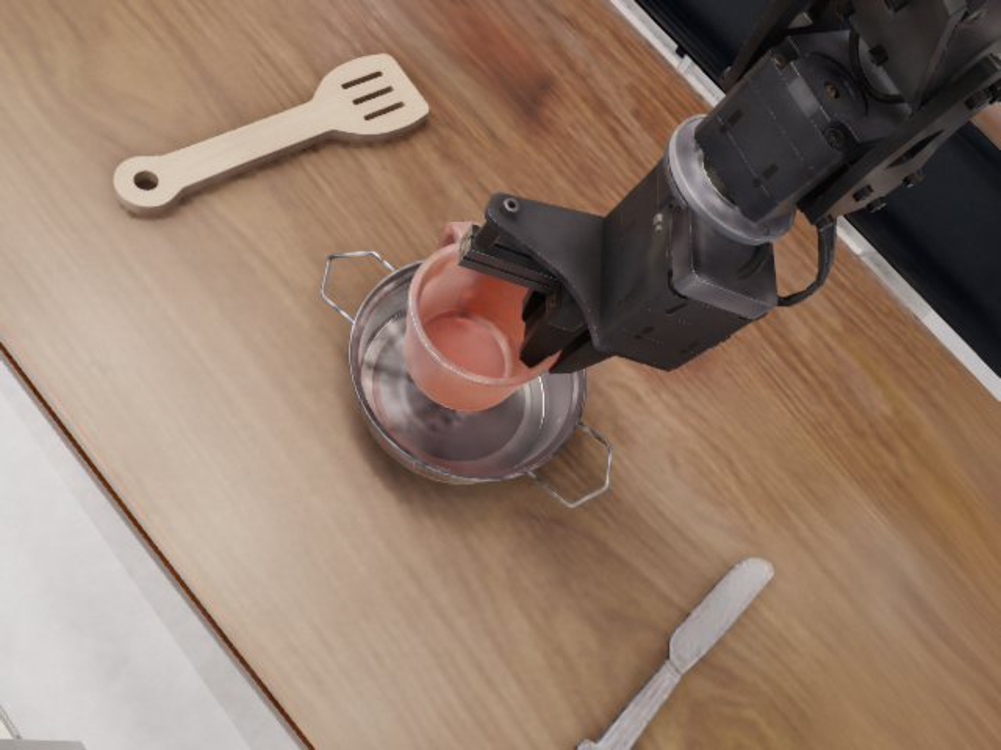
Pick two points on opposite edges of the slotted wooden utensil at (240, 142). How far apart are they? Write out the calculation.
Actual size ≈ 15.0 cm
Endpoints: (114, 185), (412, 85)
Size in the image = √((412 − 114)² + (185 − 85)²) = 314 px
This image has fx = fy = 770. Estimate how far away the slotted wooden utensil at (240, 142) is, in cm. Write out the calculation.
Depth = focal length × actual size / size in the image = 770 × 15.0 / 314 = 36.8 cm
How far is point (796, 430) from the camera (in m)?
0.39
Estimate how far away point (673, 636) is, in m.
0.32
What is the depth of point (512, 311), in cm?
30.9
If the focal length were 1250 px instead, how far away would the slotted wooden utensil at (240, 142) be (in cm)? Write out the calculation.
Depth = focal length × actual size / size in the image = 1250 × 15.0 / 314 = 59.7 cm
